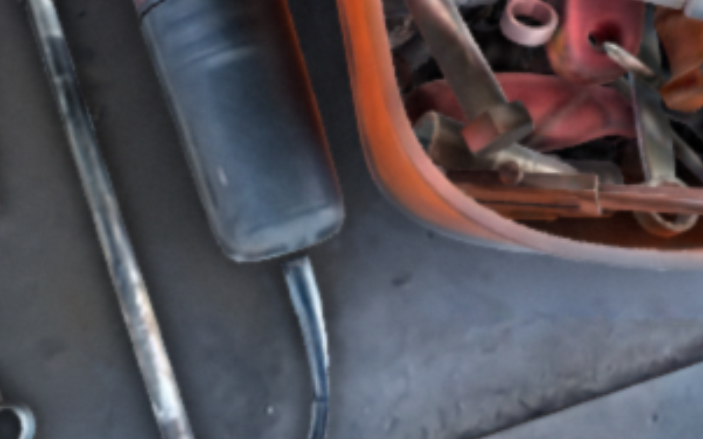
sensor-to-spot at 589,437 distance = 31.1 cm
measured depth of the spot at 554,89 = 27.9 cm
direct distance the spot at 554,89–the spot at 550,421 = 14.4 cm
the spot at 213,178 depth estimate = 25.3 cm
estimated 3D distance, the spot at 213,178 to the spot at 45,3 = 11.9 cm
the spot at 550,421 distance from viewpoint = 30.9 cm
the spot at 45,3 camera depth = 28.1 cm
